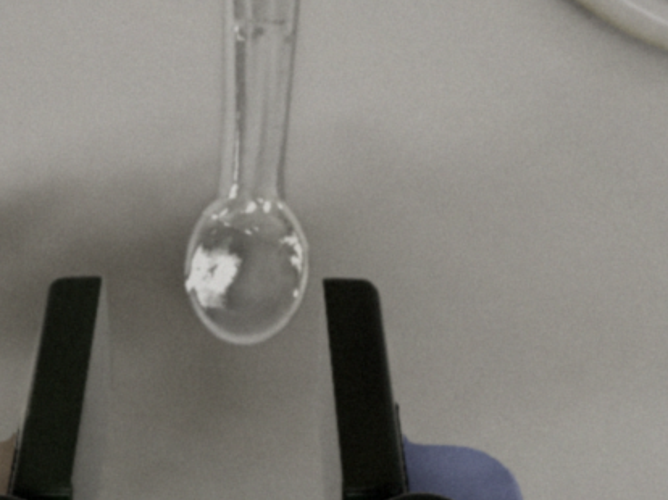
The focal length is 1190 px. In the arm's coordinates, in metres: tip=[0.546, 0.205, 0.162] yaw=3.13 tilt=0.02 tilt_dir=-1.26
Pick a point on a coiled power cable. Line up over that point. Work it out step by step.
Coiled power cable: pixel (657, 15)
Spot straight below the gripper: (230, 37)
Gap right in the picture ≈ 0.076 m
Gap up in the picture ≈ 0.010 m
Picture right, in the arm's axes = (cos(yaw), sin(yaw)) = (cos(3.13), sin(3.13)) = (-1.000, 0.012)
Picture up, in the arm's axes = (-sin(yaw), cos(yaw)) = (-0.012, -1.000)
Move = gap right × picture right + gap up × picture up = 0.076 × (-1.000, 0.012) + 0.010 × (-0.012, -1.000) = (-0.076, -0.009) m
Target = tip + move = (0.546, 0.205) + (-0.076, -0.009) = (0.470, 0.196) m
Distance to move = √((-0.076)² + (-0.009)²) = 0.077 m
Lined up to begin with (within 0.02 m)? 0.077 ≥ 0.02, so no
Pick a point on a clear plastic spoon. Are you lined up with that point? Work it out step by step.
Clear plastic spoon: pixel (229, 250)
Spot straight below the gripper: (230, 37)
Gap right in the picture ≈ 0.000 m
Gap up in the picture ≈ -0.050 m
Picture right, in the arm's axes = (cos(yaw), sin(yaw)) = (cos(3.13), sin(3.13)) = (-1.000, 0.012)
Picture up, in the arm's axes = (-sin(yaw), cos(yaw)) = (-0.012, -1.000)
Move = gap right × picture right + gap up × picture up = 0.000 × (-1.000, 0.012) + (-0.050) × (-0.012, -1.000) = (0.001, 0.050) m
Target = tip + move = (0.546, 0.205) + (0.001, 0.050) = (0.547, 0.255) m
Distance to move = √(0.001² + 0.050²) = 0.050 m
Lined up (within 0.02 m)? 0.050 ≥ 0.02, so no
